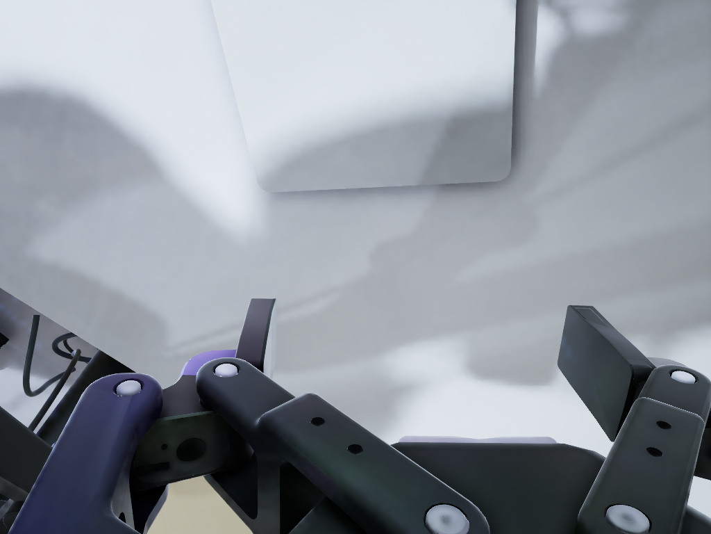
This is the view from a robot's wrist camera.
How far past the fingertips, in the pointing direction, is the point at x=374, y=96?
About 7.6 cm.
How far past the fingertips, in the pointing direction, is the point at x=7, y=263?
About 14.4 cm.
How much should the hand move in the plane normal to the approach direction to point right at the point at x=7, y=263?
Left by 21.2 cm; down by 3.2 cm.
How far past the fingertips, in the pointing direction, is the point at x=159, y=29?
About 9.4 cm.
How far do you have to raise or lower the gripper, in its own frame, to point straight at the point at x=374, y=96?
Up by 6.2 cm.
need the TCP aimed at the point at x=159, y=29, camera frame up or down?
Up.
